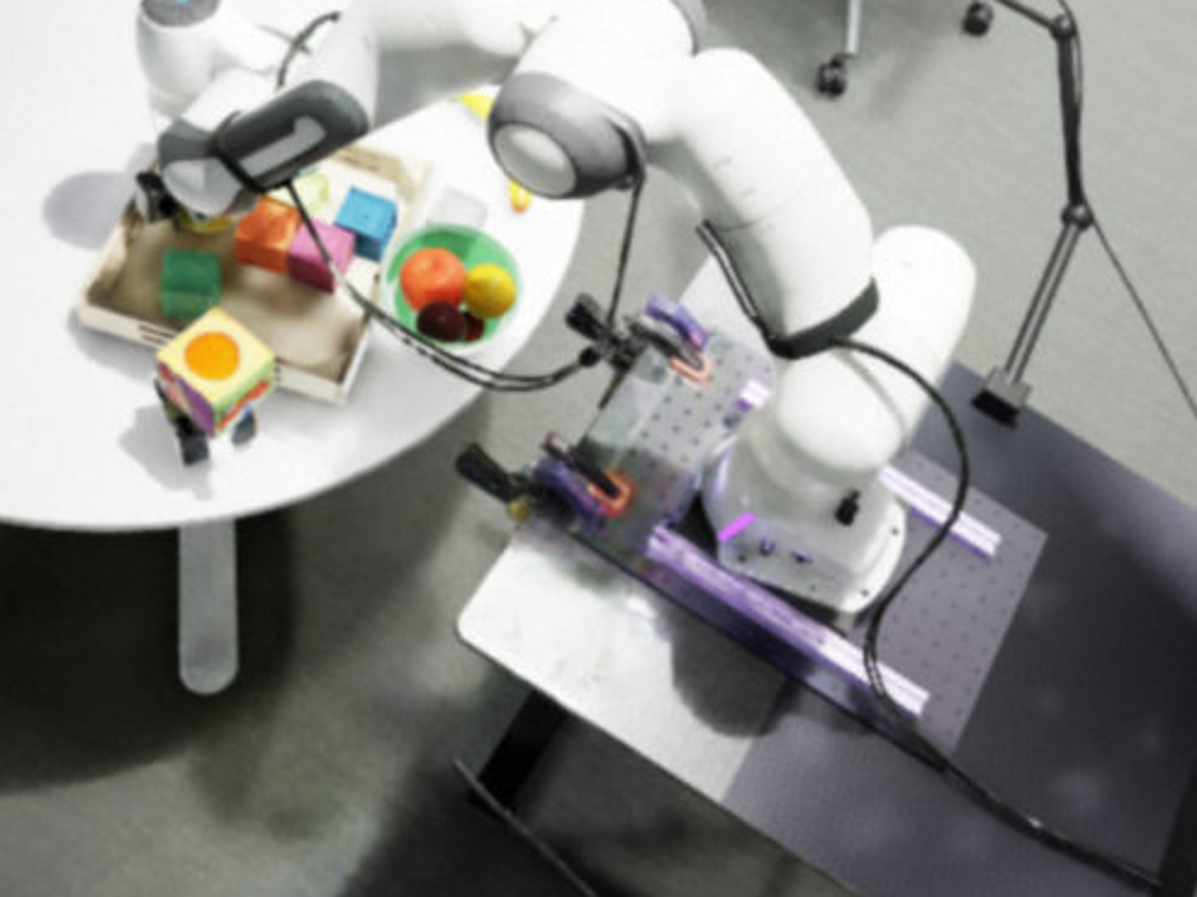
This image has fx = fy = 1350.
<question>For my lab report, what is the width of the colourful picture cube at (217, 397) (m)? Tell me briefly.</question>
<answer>Somewhere near 0.11 m.</answer>
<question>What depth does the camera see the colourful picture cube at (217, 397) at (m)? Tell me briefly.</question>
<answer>I'd say 1.25 m.</answer>
